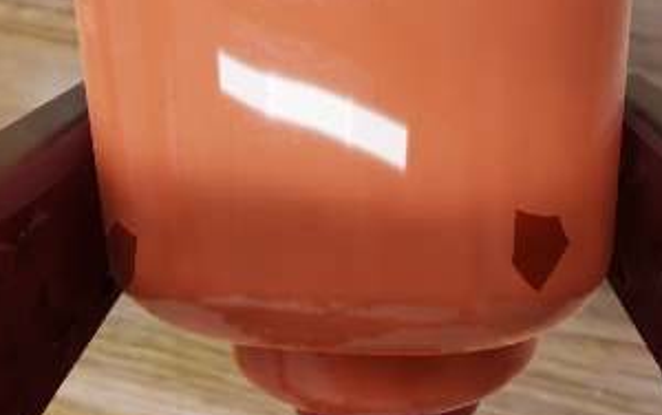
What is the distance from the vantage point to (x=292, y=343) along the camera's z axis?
0.154ft

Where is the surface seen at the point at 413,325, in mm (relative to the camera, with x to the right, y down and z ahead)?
(6, 9, 42)

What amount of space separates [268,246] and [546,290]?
2.1 centimetres

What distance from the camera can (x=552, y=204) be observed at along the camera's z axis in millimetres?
40

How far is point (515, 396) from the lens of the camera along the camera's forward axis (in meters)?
0.169

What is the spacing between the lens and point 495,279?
41 millimetres

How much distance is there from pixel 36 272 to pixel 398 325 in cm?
2.8

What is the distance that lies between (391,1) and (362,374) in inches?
1.21

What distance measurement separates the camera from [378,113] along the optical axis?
3.9cm

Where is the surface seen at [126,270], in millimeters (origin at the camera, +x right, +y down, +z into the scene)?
(-16, 5, 51)

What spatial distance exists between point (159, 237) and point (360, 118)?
1.9cm

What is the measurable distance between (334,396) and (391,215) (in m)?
0.019

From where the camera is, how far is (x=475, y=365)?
0.051m

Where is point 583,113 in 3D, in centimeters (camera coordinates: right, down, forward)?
(1.9, -0.7, 4.0)

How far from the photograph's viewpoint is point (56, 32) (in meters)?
0.180

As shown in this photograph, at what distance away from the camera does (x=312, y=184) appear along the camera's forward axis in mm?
41

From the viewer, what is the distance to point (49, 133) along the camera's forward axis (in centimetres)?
5.4
